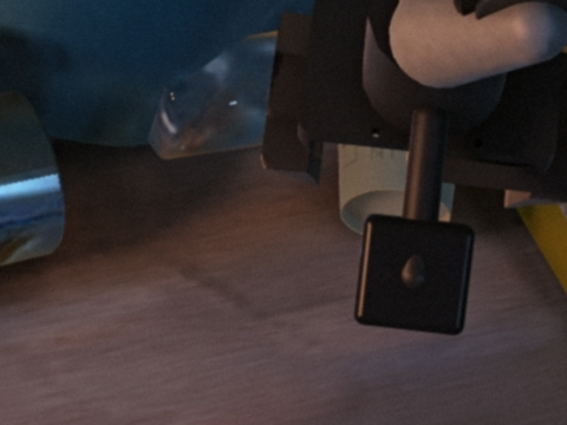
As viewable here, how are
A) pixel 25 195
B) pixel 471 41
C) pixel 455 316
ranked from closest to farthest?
pixel 471 41 → pixel 455 316 → pixel 25 195

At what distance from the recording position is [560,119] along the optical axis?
721mm

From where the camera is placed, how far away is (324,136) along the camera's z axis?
69.2 cm

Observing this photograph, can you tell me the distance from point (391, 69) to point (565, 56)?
114mm

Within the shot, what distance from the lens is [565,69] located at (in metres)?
0.738

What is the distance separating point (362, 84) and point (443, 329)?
0.109 metres

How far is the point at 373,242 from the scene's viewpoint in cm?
65.6

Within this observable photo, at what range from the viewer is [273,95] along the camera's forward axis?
0.724 metres

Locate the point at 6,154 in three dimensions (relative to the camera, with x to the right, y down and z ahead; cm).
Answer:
(-12.2, -2.6, 76.8)

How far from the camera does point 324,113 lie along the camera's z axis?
69.5 centimetres

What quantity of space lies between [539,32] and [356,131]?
12.1cm

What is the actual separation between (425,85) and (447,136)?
0.027m

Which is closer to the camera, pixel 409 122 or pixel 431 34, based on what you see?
pixel 431 34

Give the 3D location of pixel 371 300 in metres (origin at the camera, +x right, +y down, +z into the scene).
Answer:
(0.033, 0.033, 0.657)

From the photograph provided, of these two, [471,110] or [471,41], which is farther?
[471,110]

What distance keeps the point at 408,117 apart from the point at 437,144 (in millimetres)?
22

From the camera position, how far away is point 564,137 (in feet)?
2.354

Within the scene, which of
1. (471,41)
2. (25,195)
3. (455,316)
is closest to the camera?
(471,41)

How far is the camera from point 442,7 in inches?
24.56

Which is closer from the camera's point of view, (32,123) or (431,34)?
(431,34)

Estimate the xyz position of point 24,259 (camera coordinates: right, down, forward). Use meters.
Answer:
(-0.119, 0.021, 0.802)

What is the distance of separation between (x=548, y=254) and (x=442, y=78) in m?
0.292

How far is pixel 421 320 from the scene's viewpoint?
65.6 centimetres
